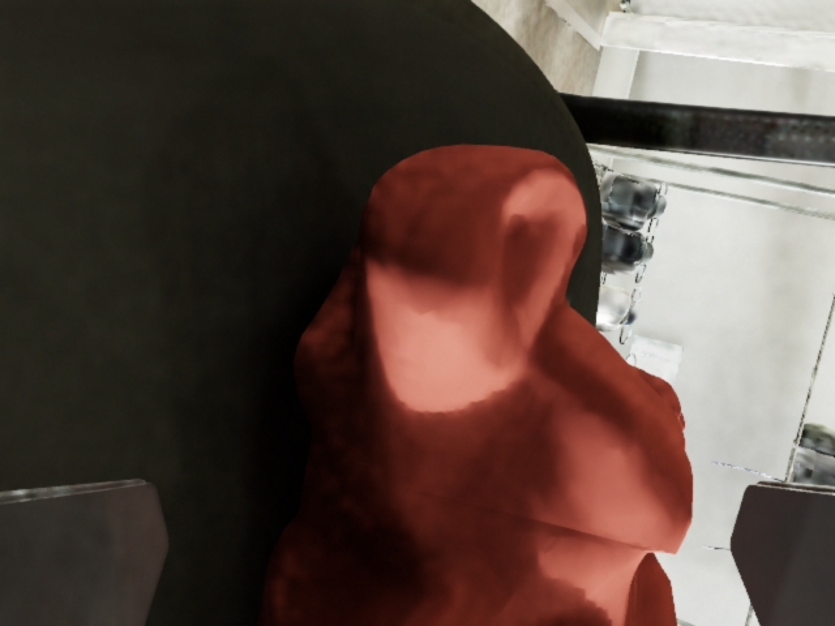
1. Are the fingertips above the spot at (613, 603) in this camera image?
yes
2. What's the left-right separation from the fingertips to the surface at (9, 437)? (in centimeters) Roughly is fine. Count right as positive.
-7
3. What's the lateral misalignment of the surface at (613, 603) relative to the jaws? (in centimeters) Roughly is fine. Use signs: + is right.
+4
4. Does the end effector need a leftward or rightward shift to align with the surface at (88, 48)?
left
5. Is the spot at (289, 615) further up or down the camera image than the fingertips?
down
